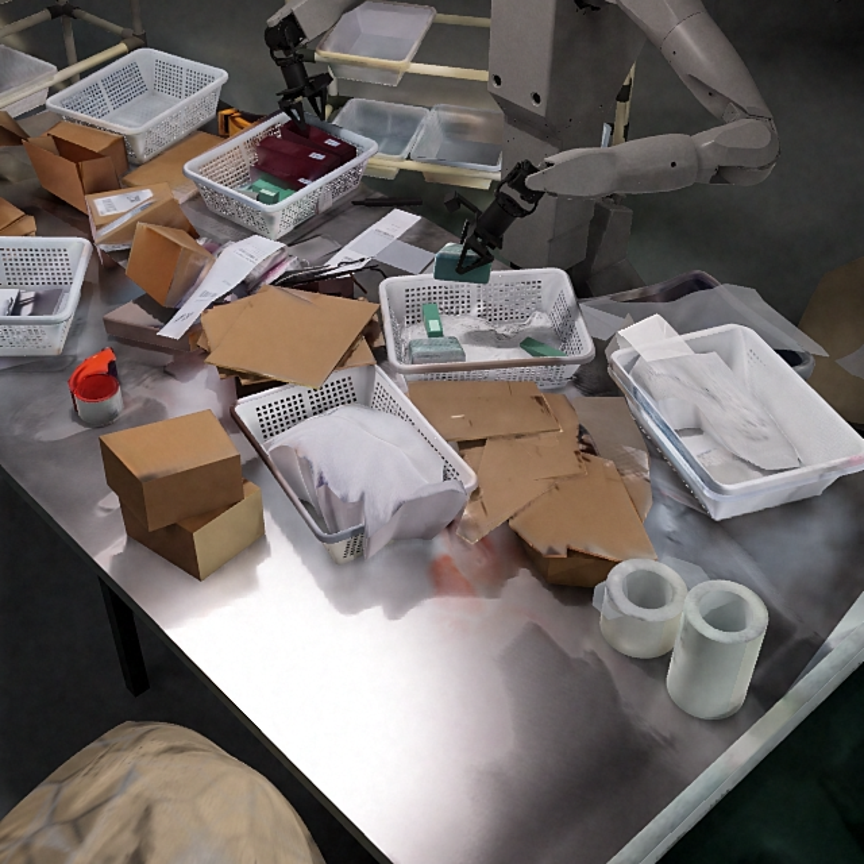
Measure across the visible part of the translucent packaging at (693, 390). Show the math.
Real size ≈ 36.9 cm
Opposite edges: (635, 323), (761, 468)
Size in the image = √((761 − 635)² + (468 − 323)²) = 192 px
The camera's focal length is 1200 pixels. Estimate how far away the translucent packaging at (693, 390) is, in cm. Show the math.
Distance from the camera = focal length × real size / size in the image = 1200 × 36.9 / 192 = 230.6 cm
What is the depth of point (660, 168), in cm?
225.3
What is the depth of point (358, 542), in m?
2.02
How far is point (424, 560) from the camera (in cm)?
207.4
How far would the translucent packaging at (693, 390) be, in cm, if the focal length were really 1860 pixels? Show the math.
Distance from the camera = focal length × real size / size in the image = 1860 × 36.9 / 192 = 357.5 cm
